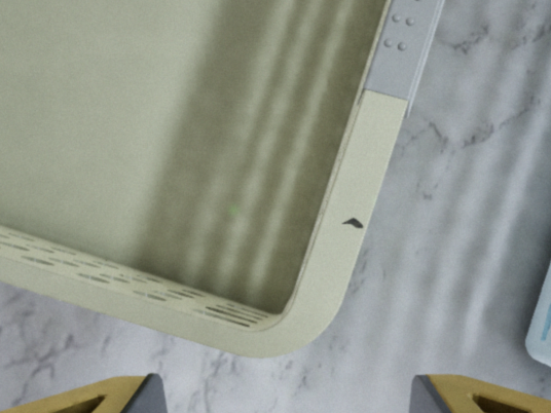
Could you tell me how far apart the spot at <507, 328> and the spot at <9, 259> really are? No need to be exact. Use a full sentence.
The distance of the spot at <507, 328> from the spot at <9, 259> is about 16 centimeters.
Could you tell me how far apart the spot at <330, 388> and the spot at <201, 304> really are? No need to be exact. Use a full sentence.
The distance of the spot at <330, 388> from the spot at <201, 304> is about 7 centimeters.
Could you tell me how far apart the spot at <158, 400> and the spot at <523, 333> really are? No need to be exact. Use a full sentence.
The distance of the spot at <158, 400> from the spot at <523, 333> is about 16 centimeters.
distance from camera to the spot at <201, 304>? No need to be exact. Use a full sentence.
The spot at <201, 304> lies at roughly 18 centimeters from the camera.
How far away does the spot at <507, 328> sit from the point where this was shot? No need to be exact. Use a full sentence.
The photo places the spot at <507, 328> at a depth of 22 centimeters.
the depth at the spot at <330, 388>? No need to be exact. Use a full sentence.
The distance from the camera to the spot at <330, 388> is 22 centimeters.
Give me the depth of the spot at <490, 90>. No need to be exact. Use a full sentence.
The spot at <490, 90> has a depth from the camera of 23 centimeters.
